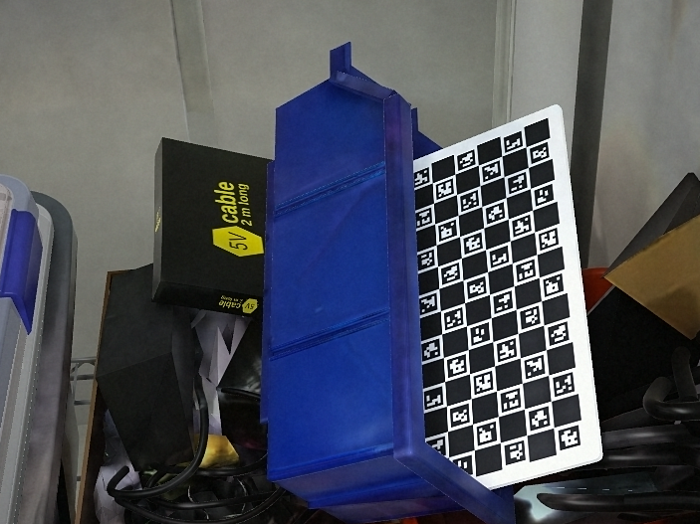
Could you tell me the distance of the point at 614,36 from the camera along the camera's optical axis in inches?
52.48

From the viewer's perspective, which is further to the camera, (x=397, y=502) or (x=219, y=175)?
(x=219, y=175)

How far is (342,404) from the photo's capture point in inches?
34.97

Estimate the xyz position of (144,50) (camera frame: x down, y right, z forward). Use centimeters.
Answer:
(-29.1, -28.1, 183.0)

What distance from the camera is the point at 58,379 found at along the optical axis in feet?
3.263

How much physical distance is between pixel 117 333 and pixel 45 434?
105mm

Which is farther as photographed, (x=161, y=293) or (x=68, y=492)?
(x=68, y=492)

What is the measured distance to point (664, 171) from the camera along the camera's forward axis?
1208 millimetres

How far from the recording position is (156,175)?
3.955 ft

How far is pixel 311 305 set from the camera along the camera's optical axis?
94.4 cm

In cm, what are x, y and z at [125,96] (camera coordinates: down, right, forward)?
(-23.2, -31.4, 187.4)

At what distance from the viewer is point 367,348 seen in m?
0.896

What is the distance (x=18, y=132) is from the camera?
6.212 ft

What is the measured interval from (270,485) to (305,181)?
23.1 cm

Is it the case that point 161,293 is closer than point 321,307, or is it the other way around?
point 321,307

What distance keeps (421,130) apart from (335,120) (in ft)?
3.131

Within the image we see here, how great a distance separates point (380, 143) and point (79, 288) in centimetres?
120.2
